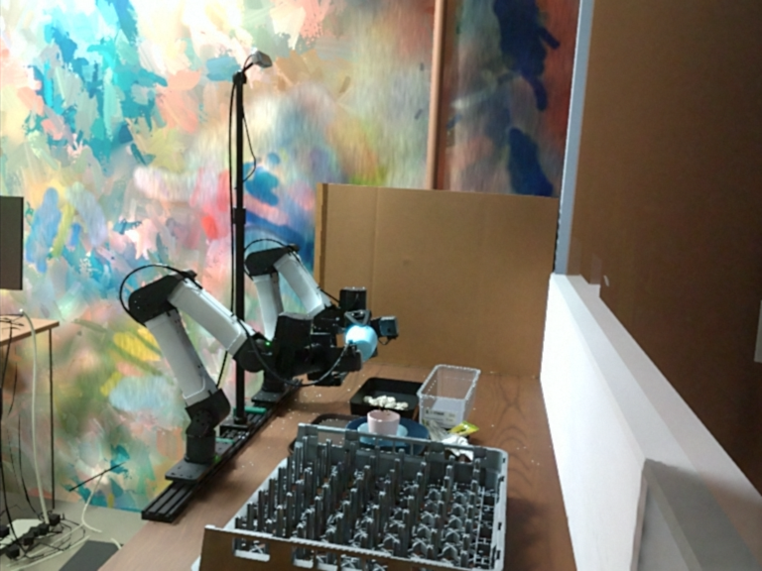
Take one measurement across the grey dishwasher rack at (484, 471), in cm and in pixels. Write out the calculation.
Real size ≈ 50.6 cm
Edges: (251, 497), (505, 497)
Apparent size = 505 - 251 = 254 px
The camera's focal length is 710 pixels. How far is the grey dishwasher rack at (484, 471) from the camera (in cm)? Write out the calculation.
Distance from the camera = focal length · real size / apparent size = 710 · 50.6 / 254 = 141.4 cm
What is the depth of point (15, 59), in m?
2.688
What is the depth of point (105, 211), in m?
2.707
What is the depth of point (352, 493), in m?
1.292
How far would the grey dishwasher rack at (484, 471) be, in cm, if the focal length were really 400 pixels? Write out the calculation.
Distance from the camera = focal length · real size / apparent size = 400 · 50.6 / 254 = 79.7 cm
